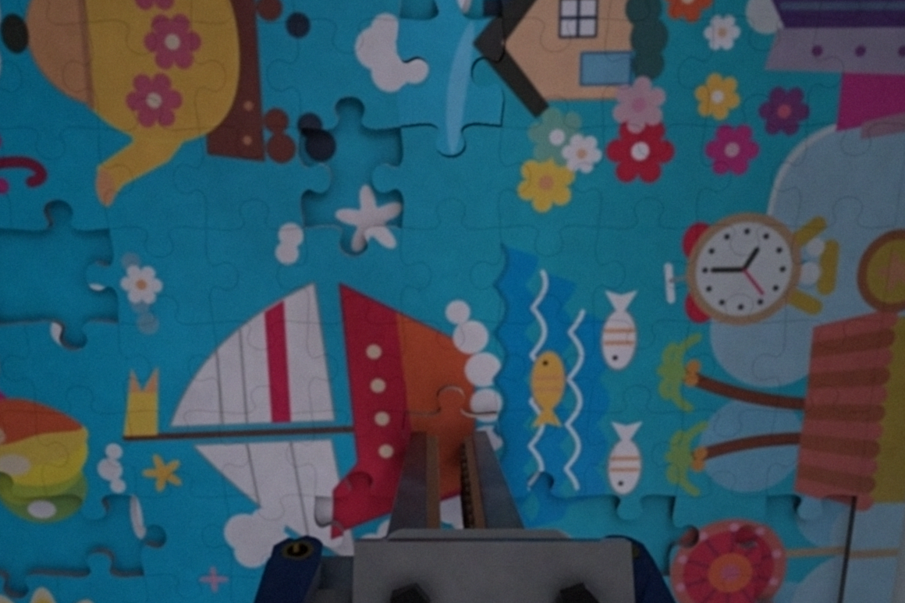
What forward advance puts the fingertips level with pixel (x=72, y=498)? Measure in cm.
Answer: 1.4 centimetres
how far should the hand go to the side and up or down to be in front of pixel (x=72, y=498)
Measure in cm.
Answer: left 11.6 centimetres / down 1.7 centimetres
Please say distance from gripper finger tip until pixel (x=378, y=430). Measure in cm.
Answer: 2.4 centimetres
The gripper tips — how far from pixel (x=417, y=138)? Measure in cm.
Answer: 9.3 centimetres
